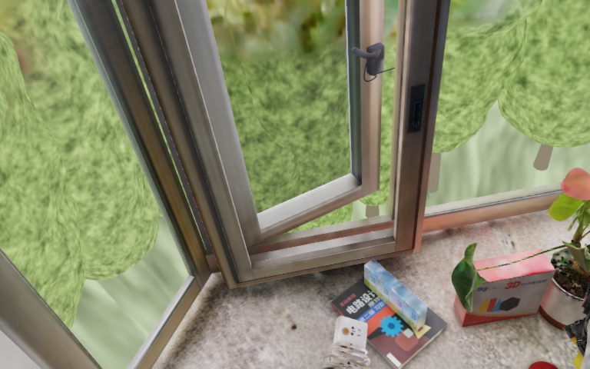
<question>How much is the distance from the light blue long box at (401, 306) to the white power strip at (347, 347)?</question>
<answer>0.19 metres.</answer>
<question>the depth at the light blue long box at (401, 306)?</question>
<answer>1.31 metres.</answer>
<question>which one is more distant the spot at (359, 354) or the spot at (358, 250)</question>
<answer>The spot at (358, 250).</answer>
